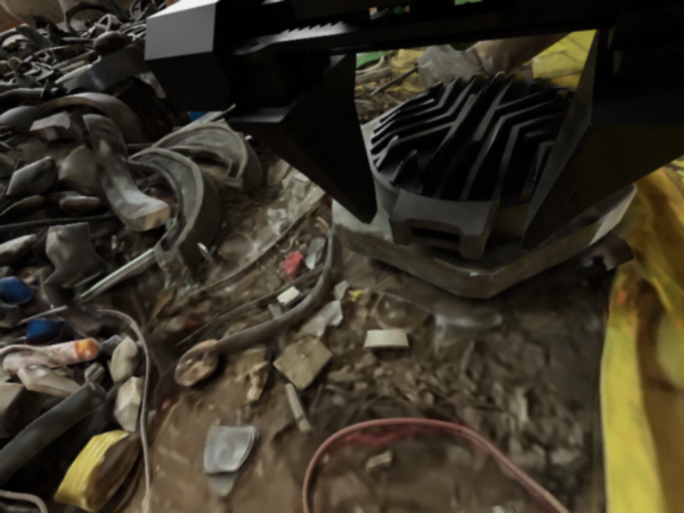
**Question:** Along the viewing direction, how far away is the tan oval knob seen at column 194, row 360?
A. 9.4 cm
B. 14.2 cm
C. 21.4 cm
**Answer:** C. 21.4 cm

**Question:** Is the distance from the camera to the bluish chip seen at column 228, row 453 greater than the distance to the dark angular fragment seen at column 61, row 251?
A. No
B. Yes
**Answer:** A. No

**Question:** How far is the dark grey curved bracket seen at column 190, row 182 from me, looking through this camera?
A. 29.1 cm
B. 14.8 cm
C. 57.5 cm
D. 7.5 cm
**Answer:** A. 29.1 cm

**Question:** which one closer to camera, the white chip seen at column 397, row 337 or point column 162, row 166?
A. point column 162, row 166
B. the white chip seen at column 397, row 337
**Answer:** B. the white chip seen at column 397, row 337

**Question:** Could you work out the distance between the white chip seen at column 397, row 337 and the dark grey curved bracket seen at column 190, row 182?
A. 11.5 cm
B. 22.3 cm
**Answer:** B. 22.3 cm

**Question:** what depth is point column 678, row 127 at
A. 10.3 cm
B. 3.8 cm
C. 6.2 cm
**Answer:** C. 6.2 cm

